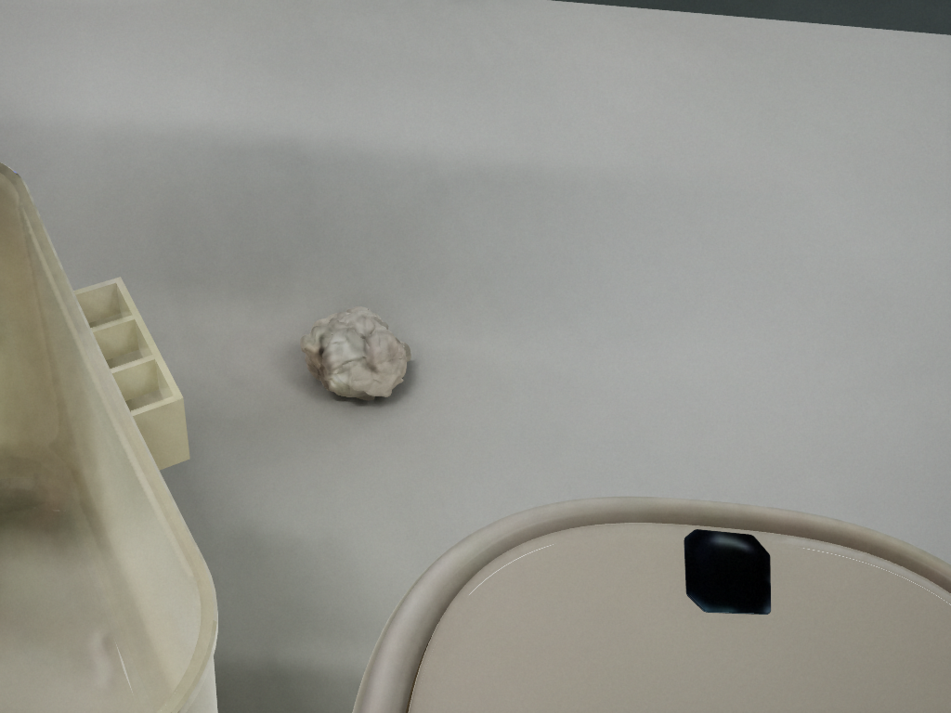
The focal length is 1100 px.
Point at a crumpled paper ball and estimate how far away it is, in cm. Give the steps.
Position in the image: (365, 363)
Edges: (320, 319), (391, 391)
Span in pixels = √((391 - 320)² + (391 - 319)²) = 101 px
Physical span ≈ 3.8 cm
Depth = focal length × physical span / span in pixels = 1100 × 3.8 / 101 = 41.4 cm
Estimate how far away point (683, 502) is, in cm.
22.0
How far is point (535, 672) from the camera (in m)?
0.189
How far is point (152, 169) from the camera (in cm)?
51.5
